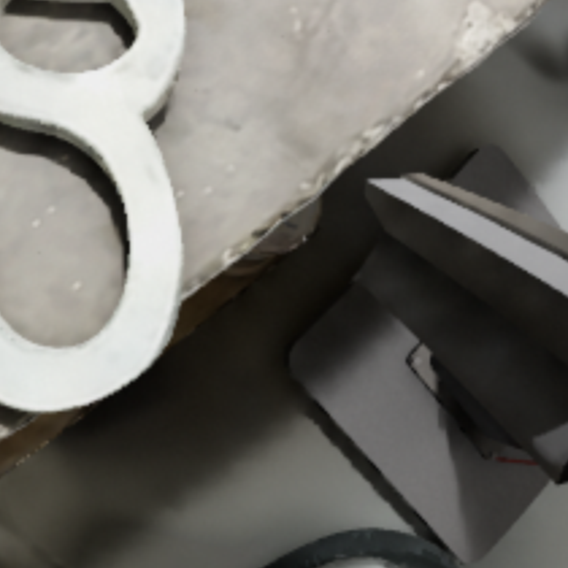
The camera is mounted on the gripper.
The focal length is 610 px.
1. is the surface at (244, 14) more distant from the lens than the surface at (531, 315)
Yes
2. In terms of depth, which comes first from the camera: the surface at (466, 20) or the surface at (531, 380)? Use a full sentence.
Depth-wise, of the surface at (466, 20) and the surface at (531, 380), the nearer is the surface at (531, 380).
3. The surface at (250, 96) is how far from the camera? Report lengths in metres. Use a full sentence.
The range from the camera to the surface at (250, 96) is 0.212 metres.
4. Which is nearer to us in this shot, the surface at (453, 44) or the surface at (412, 296)? Use a full sentence.
Of the surface at (453, 44) and the surface at (412, 296), the one in front from the camera's view is the surface at (412, 296).
5. How far off is the surface at (412, 296) from the surface at (466, 20)? Report lengths in metres. Use a full sentence.
The vector from the surface at (466, 20) to the surface at (412, 296) has a length of 0.189 metres.
6. Estimate, in the real 3D scene, the distance from the surface at (453, 44) to the surface at (531, 315). Report lengths in metres. Use a full sentence.
Measured in 3D, the distance from the surface at (453, 44) to the surface at (531, 315) is 0.200 metres.
